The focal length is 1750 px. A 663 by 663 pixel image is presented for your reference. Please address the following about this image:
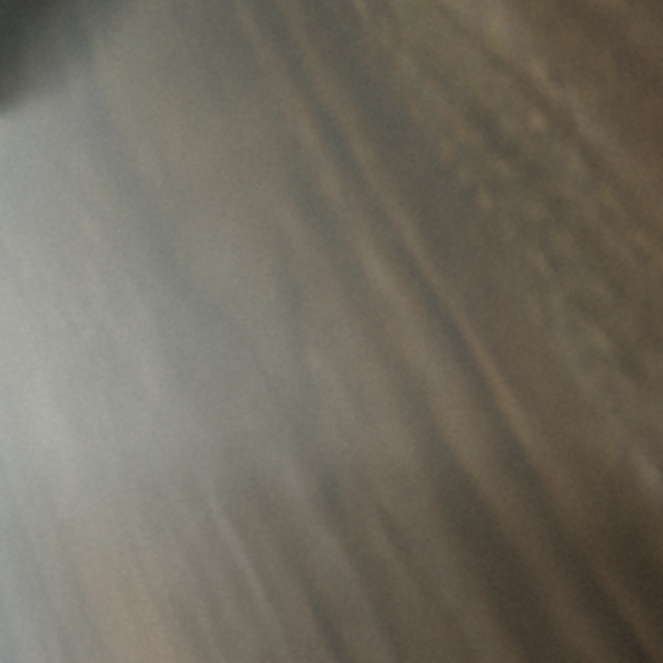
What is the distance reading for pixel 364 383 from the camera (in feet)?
0.824

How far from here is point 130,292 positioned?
30.7 cm

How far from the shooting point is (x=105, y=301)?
315 mm

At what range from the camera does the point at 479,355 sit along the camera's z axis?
0.230 metres

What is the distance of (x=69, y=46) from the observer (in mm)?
324

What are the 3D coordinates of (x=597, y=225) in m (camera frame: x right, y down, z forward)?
(0.032, -0.013, 0.212)

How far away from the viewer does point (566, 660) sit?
218 mm

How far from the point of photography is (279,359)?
269mm

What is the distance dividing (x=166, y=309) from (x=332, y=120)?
56 mm

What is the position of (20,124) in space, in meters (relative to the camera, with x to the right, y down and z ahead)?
(-0.061, -0.041, 0.342)

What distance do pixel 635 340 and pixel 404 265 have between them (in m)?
0.045

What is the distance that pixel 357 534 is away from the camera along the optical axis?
253 millimetres

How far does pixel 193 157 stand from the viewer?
28.9 cm

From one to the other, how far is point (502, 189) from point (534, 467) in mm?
36

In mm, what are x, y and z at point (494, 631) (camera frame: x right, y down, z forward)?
(21, 39, 229)

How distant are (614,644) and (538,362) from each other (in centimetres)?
3.6
